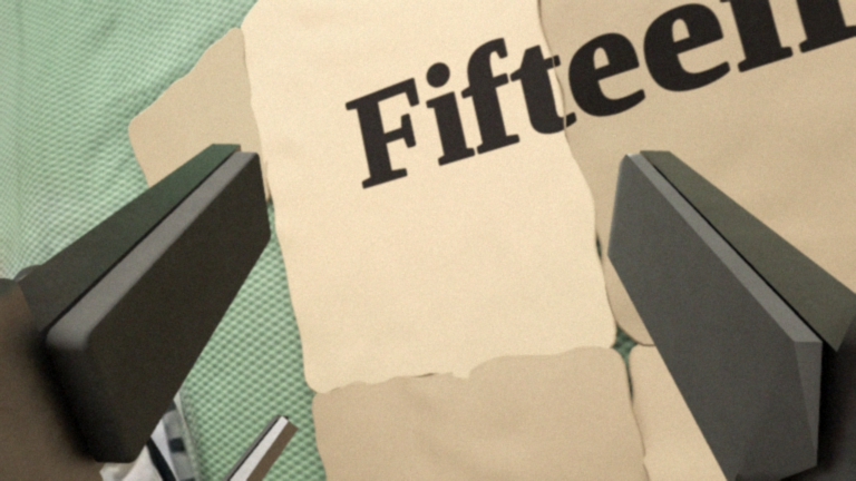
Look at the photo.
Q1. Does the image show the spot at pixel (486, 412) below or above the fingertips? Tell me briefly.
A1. The spot at pixel (486, 412) appears below the fingertips in the image.

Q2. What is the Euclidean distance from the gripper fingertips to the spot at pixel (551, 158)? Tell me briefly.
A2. My estimate: 239 millimeters.

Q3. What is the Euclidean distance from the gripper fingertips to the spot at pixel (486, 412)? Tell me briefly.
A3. My estimate: 264 millimeters.

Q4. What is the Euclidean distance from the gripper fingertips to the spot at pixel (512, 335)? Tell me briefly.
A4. My estimate: 246 millimeters.

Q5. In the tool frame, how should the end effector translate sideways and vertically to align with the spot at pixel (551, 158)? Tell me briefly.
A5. Shift 63 millimeters to the right and 72 millimeters down.

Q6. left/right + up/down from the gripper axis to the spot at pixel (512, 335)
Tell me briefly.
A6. Move 43 millimeters to the right and 166 millimeters down.

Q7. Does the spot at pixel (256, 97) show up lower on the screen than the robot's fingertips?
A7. No.

